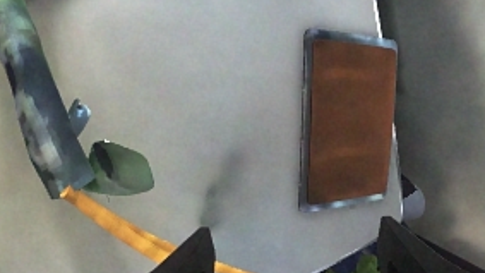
finger-to-pixel [285, 189] gap (cm): 33.8
gripper lateral delta to pixel [103, 9] (cm): left by 19.2
pixel [103, 9] forward separation from the jaw tips along the approach axis (cm): 26.0
